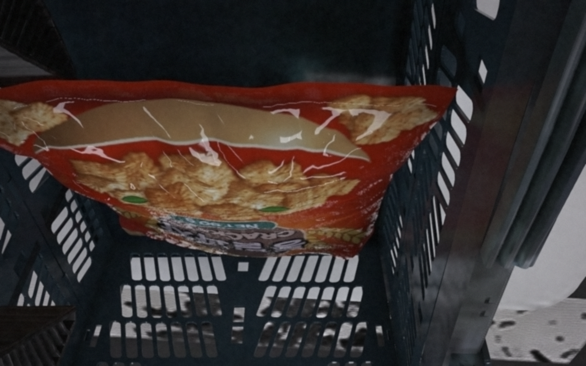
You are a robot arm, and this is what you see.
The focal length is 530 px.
(1) What's the front-to-back distance from point <41, 320> to point <448, 56>, relative to the camera?
Solution: about 2.8 centimeters
(2) What's the front-to-back distance from point <199, 57> to point <263, 347>, relative to the camera?
Solution: about 165.8 centimeters
(3) What's the front-to-back distance from the red-orange snack bag seen at <238, 178> to point <398, 31>, relative to the camera?
Solution: about 6.8 centimeters
(4) What's the front-to-back distance from point <167, 63> to point <503, 335>, relative to the camera?
Solution: about 157.2 centimeters
